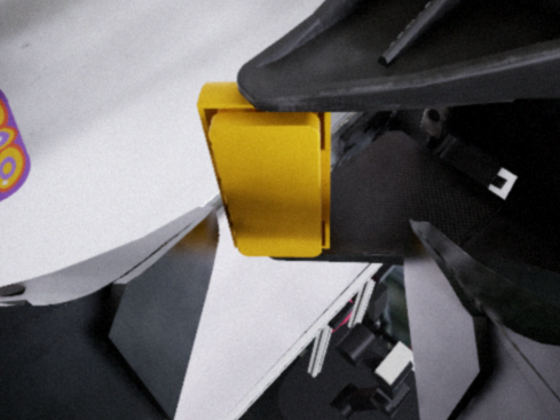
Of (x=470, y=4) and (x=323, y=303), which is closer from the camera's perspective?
(x=470, y=4)

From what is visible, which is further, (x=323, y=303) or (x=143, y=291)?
(x=323, y=303)

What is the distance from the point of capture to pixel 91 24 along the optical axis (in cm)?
24.5

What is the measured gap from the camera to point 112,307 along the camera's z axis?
8.4 cm

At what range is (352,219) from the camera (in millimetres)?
176

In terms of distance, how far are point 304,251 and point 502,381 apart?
92 millimetres

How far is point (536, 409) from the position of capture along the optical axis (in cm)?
6.2

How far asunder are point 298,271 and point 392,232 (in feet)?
1.69

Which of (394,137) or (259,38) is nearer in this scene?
(394,137)

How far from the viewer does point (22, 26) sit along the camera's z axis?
0.728ft

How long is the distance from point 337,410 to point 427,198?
99.6 centimetres

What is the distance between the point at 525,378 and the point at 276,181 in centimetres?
8.1

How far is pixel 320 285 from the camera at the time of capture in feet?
2.63

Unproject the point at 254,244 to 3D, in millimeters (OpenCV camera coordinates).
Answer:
(-8, 11, 160)

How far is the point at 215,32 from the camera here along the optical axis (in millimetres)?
309

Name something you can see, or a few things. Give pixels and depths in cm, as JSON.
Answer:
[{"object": "yellow toy brick", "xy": [281, 220], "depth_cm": 14.8}, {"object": "purple toy brick", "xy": [6, 174], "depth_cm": 22.3}]

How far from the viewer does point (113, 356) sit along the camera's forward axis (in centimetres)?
9.0

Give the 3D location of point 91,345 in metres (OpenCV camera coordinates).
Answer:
(-0.029, 0.021, 0.081)
